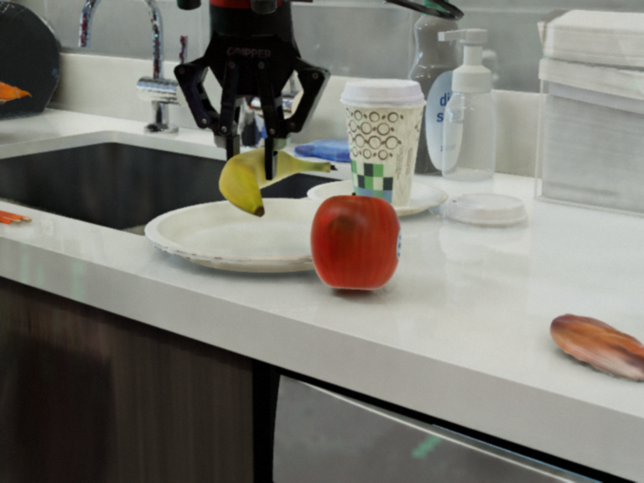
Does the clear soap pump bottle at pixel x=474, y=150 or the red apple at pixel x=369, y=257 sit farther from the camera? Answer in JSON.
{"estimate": "clear soap pump bottle"}
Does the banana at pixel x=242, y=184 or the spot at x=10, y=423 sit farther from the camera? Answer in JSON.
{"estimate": "spot at x=10, y=423"}
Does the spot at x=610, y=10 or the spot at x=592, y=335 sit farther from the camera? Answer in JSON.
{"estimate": "spot at x=610, y=10"}
